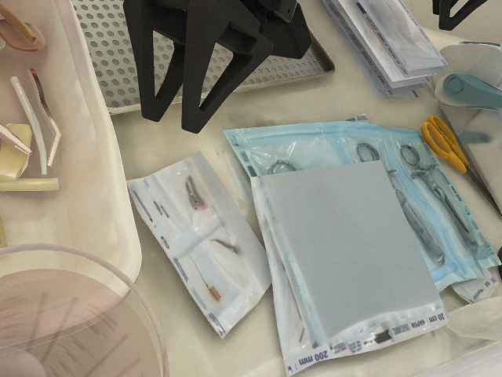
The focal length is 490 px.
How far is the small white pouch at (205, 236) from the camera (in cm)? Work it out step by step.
Actual size ≈ 12.3 cm
Opposite edges: (162, 168), (251, 309)
Size in the image = sqrt((251 - 162)^2 + (309 - 168)^2) = 167 px
Distance = focal length * actual size / size in the image = 490 * 12.3 / 167 = 36.1 cm
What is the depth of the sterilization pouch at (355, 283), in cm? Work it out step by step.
Actual size ≈ 16.2 cm
Opposite edges: (333, 165), (368, 351)
Size in the image = sqrt((368 - 333)^2 + (351 - 165)^2) = 189 px
Distance = focal length * actual size / size in the image = 490 * 16.2 / 189 = 42.0 cm
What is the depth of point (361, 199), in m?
0.451
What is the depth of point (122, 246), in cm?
26.5
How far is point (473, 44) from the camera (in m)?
0.635
